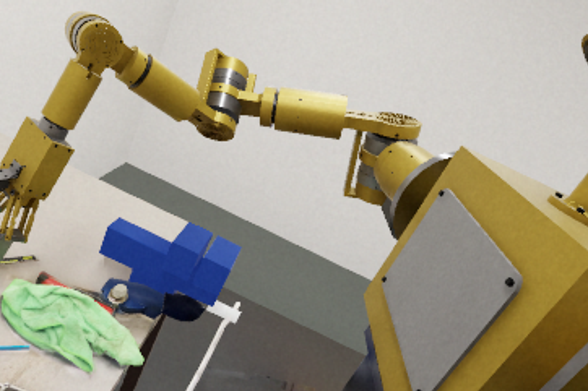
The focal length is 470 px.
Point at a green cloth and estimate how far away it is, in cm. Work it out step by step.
Location: (90, 330)
Edges: (4, 292), (142, 363)
Size in pixels = √((142 - 4)² + (363 - 292)²) = 155 px
True size ≈ 26.7 cm
Distance from the camera = focal length × true size / size in pixels = 470 × 26.7 / 155 = 81.0 cm
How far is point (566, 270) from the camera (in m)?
0.34
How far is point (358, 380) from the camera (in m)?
0.62
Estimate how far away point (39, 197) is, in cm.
70.5
